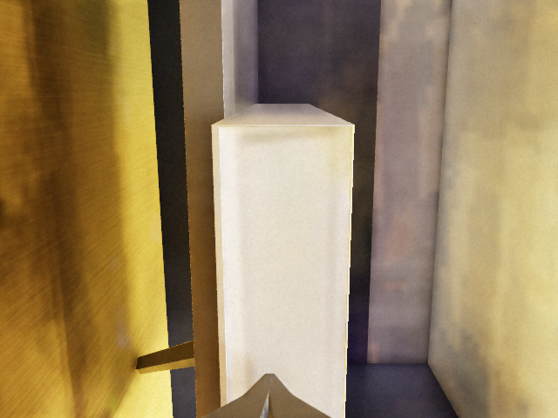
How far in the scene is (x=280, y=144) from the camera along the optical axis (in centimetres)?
16.0

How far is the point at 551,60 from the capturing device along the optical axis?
11.84 inches

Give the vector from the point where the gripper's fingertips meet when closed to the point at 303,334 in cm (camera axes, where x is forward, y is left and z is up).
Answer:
(0.4, -1.2, 1.8)

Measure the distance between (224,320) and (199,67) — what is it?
0.096m

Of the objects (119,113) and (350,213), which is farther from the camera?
(119,113)

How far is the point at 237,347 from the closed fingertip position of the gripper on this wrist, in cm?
1.8

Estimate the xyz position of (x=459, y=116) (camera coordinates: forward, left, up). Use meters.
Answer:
(0.453, -0.165, 0.085)

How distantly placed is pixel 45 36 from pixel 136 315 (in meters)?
0.309

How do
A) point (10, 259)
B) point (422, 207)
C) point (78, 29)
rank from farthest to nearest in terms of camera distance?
point (422, 207), point (78, 29), point (10, 259)

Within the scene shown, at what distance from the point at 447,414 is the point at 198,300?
35.1 cm

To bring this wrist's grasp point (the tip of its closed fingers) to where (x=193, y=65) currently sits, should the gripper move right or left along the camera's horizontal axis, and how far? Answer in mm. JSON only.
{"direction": "left", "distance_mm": 30}

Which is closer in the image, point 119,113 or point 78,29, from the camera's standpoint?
point 78,29

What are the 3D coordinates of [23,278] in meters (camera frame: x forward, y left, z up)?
(0.302, 0.155, -0.042)

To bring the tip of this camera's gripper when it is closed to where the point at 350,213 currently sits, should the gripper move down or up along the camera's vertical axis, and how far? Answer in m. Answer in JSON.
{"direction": "up", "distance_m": 0.061}

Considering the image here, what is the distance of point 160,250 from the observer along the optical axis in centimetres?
64.7

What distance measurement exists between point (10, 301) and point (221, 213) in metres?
0.190

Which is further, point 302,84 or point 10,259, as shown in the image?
point 302,84

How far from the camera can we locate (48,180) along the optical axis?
1.096ft

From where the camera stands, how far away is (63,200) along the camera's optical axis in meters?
0.357

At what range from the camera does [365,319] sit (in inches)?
21.21

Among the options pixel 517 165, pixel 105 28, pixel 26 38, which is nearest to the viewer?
pixel 26 38

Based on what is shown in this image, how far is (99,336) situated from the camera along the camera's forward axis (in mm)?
428

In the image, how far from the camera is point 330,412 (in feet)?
0.599

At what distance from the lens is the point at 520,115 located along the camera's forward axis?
13.39 inches

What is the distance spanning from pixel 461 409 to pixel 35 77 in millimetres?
438

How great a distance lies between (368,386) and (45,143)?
379 millimetres

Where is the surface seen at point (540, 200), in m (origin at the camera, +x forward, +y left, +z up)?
(0.313, -0.165, 0.005)
